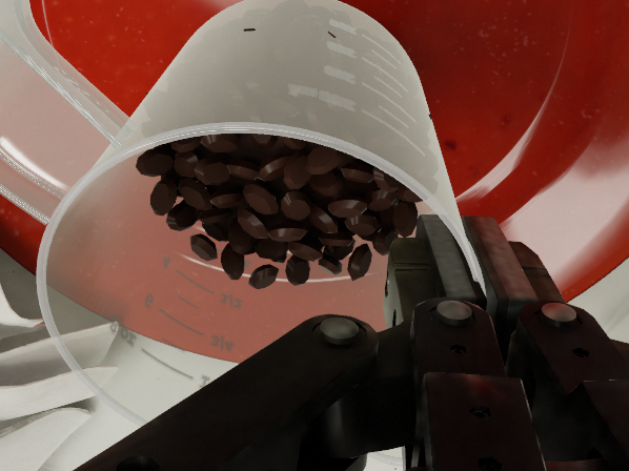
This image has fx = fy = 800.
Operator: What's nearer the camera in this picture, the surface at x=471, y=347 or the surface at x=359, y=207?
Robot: the surface at x=471, y=347
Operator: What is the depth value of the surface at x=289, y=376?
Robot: 4 inches
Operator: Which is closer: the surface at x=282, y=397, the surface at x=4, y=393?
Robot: the surface at x=282, y=397
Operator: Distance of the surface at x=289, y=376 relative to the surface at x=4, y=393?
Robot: 7 inches
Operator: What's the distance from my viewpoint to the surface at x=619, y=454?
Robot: 4 inches
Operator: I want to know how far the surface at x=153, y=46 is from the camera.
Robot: 10 inches
